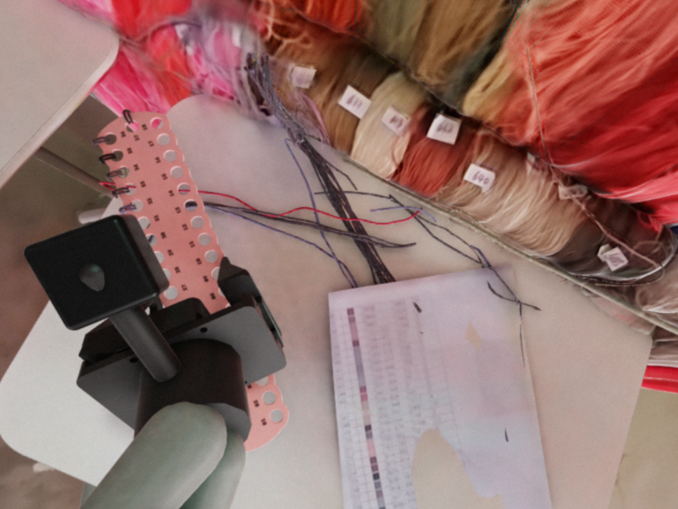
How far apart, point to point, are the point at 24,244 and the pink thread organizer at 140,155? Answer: 126.7 cm
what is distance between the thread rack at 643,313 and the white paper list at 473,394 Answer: 18.0 cm
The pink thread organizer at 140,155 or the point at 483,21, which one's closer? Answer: The point at 483,21
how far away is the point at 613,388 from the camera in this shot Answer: 38.0 cm
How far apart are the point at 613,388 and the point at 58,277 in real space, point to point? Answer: 48.8 cm
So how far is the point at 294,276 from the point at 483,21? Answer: 26.7 cm
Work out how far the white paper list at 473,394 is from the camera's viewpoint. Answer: 37.1 cm
